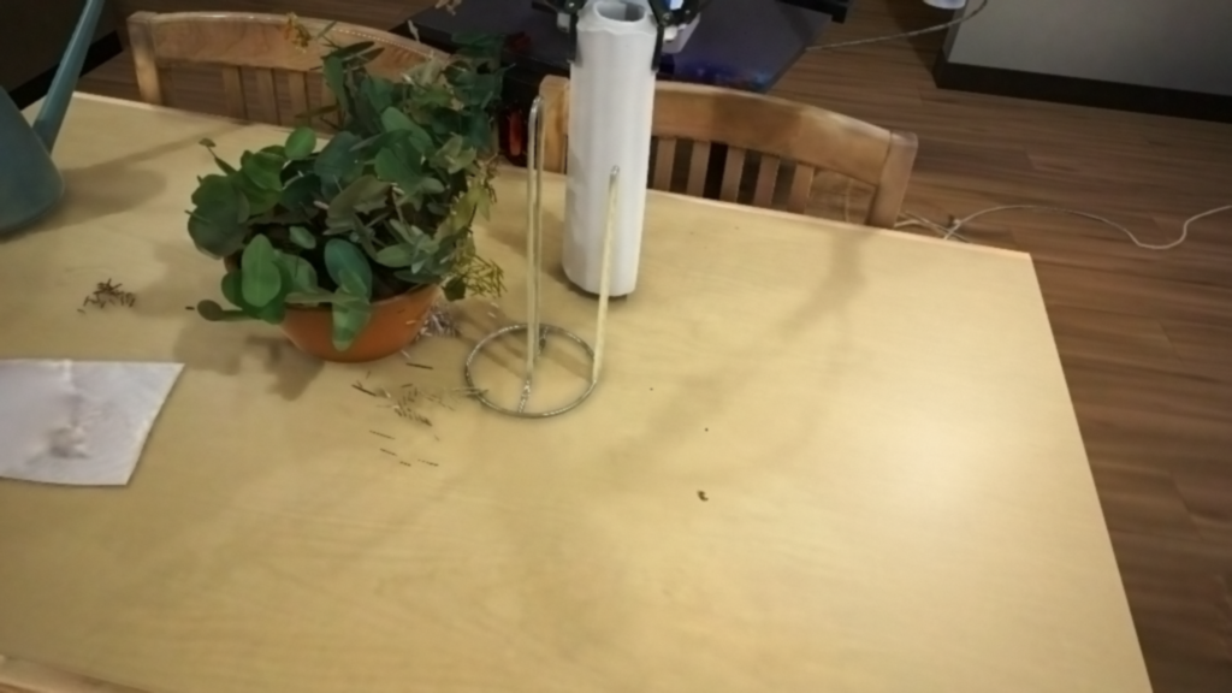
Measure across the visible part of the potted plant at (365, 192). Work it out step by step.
Real size ≈ 26.1 cm
Edges: (205, 175), (489, 205)
Apparent size = sqrt((489 - 205)^2 + (205 - 175)^2) = 286 px
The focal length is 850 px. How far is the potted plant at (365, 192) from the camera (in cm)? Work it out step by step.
Distance from the camera = focal length * real size / apparent size = 850 * 26.1 / 286 = 77.6 cm
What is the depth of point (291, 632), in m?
0.607
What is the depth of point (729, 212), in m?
1.057
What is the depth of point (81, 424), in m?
0.731
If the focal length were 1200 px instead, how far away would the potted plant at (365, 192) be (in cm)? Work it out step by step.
Distance from the camera = focal length * real size / apparent size = 1200 * 26.1 / 286 = 109.5 cm
